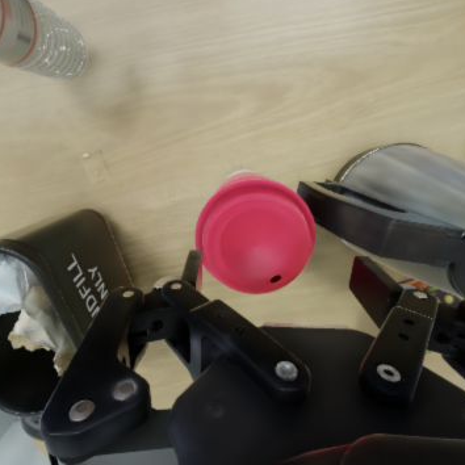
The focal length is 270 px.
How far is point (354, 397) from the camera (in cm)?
7.0
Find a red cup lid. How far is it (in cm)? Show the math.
Location: (276, 247)
Endpoints: (213, 277), (296, 193)
Span in pixels = √((296 - 213)² + (277 - 193)²) = 118 px
Real span ≈ 8.8 cm
Depth = focal length · real span / span in pixels = 270 · 8.8 / 118 = 20.1 cm
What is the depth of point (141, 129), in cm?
34.8
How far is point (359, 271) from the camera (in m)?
0.15
